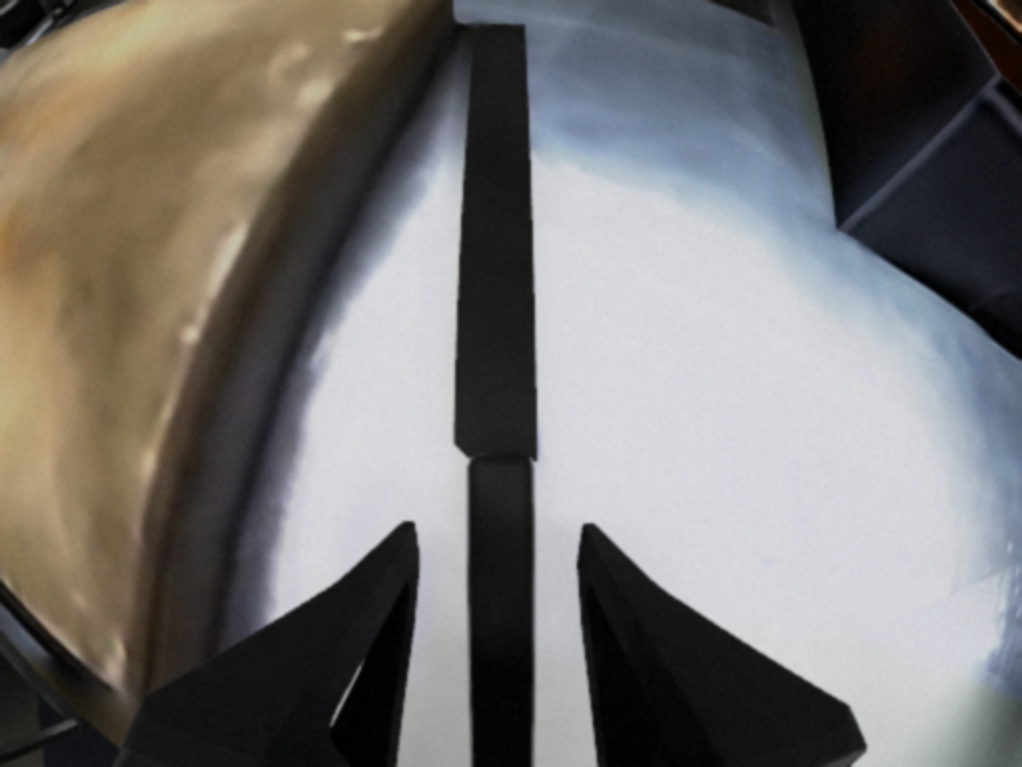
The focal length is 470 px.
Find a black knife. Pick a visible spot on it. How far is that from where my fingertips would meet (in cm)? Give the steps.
Where the fingertips would meet: pixel (498, 542), depth ≈ 10.8 cm
Black knife: pixel (508, 370), depth ≈ 13.7 cm
Forward = object depth − fingertip depth = 13.7 − 10.8 = 2.9 cm
Right of the fingertips ≈ 0.2 cm
Down from the fingertips ≈ -4.2 cm
Distance = √(forward² + right² + down²) = √(2.9² + 0.2² + (-4.2)²) = 5.1 cm
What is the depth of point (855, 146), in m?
0.14
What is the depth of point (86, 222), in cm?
10.9
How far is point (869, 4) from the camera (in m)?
0.12
